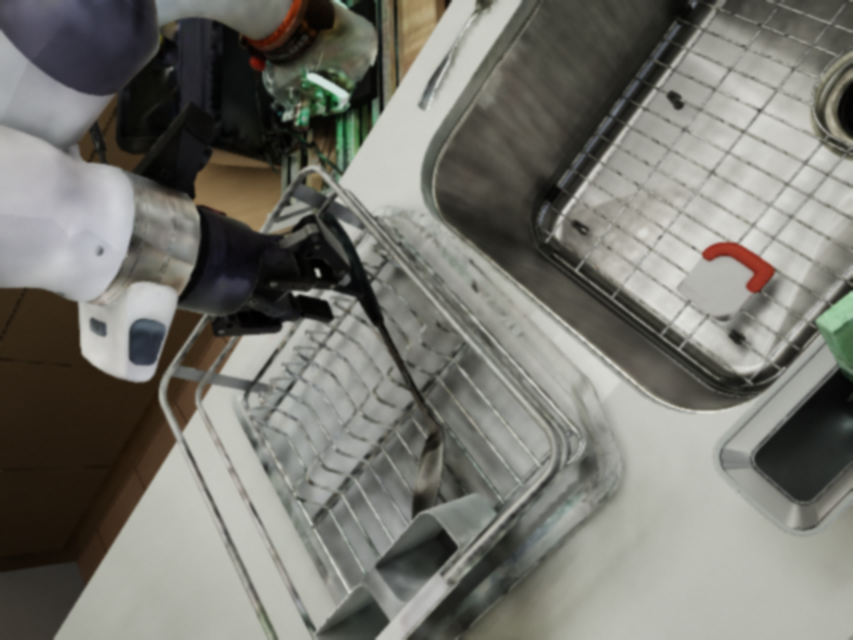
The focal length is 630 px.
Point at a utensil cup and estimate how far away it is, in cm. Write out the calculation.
Position in the image: (384, 600)
Endpoints: (384, 554), (439, 602)
Size in pixels = sqrt((439 - 384)**2 + (602 - 554)**2) = 73 px
Actual size ~ 5.6 cm
Depth = focal length * actual size / size in pixels = 630 * 5.6 / 73 = 48.3 cm
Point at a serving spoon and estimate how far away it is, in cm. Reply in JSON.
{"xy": [432, 483], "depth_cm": 56.2}
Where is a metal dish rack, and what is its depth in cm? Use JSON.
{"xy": [488, 356], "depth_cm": 45.6}
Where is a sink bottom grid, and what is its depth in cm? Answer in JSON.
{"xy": [556, 188], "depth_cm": 83.2}
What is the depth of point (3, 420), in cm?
199.0
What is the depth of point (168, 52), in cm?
101.7
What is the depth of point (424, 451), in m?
0.590
